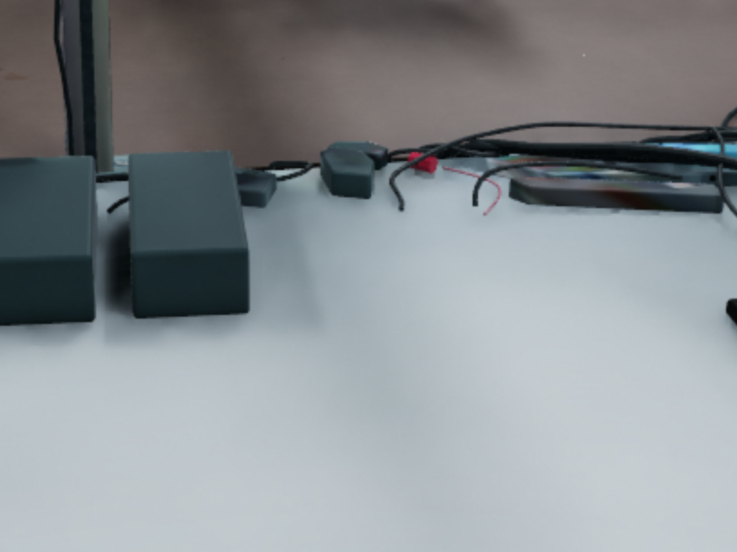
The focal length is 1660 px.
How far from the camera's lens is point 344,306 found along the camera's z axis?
4.193ft

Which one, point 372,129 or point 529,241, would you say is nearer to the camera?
point 529,241

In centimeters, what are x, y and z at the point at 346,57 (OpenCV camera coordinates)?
(-2.4, -23.8, 180.5)

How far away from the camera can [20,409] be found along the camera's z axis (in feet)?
3.707

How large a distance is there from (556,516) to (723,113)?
29.74 inches

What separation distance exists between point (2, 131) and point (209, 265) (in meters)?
0.436

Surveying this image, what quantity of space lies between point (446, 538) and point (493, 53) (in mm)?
918

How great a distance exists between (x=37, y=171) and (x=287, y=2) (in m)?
0.686

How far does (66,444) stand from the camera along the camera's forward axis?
109.2 cm

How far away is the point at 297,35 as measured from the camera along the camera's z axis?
6.131 ft

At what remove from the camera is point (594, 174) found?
149.3 centimetres

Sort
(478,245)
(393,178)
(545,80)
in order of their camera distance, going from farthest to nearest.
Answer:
(545,80) > (393,178) > (478,245)

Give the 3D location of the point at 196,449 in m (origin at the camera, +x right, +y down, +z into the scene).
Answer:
(-0.113, 0.114, 1.090)

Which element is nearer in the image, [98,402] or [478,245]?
[98,402]

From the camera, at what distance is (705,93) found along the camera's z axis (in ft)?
5.665

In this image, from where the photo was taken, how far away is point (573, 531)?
3.338ft

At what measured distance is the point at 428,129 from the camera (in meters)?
1.615
